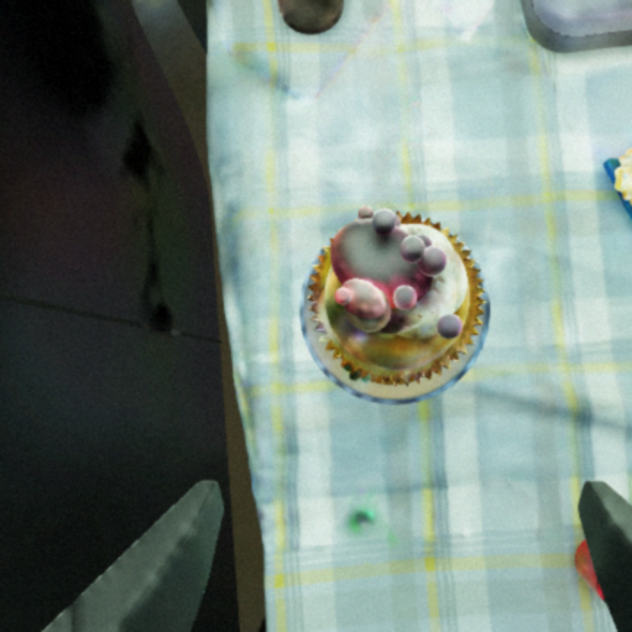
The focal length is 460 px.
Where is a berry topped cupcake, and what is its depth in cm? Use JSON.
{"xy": [398, 310], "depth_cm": 15.7}
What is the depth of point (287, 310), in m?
0.292
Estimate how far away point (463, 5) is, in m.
0.315
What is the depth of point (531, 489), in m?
0.279
